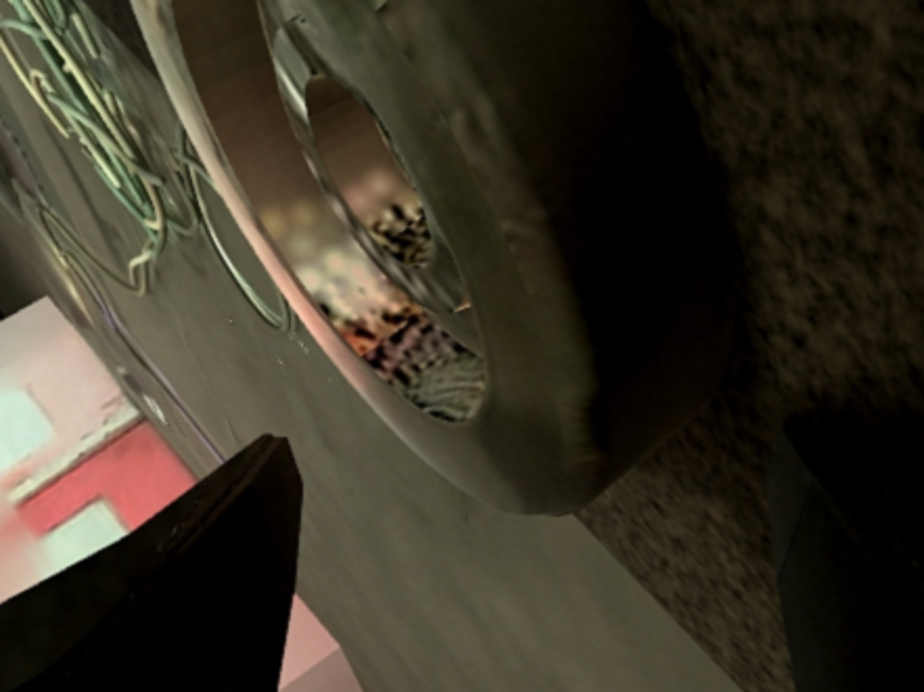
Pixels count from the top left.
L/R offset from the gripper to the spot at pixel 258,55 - left 4.0 centimetres
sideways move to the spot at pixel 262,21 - left 3.8 centimetres
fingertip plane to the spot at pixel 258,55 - 6.7 centimetres
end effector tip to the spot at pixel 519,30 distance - 4.4 centimetres
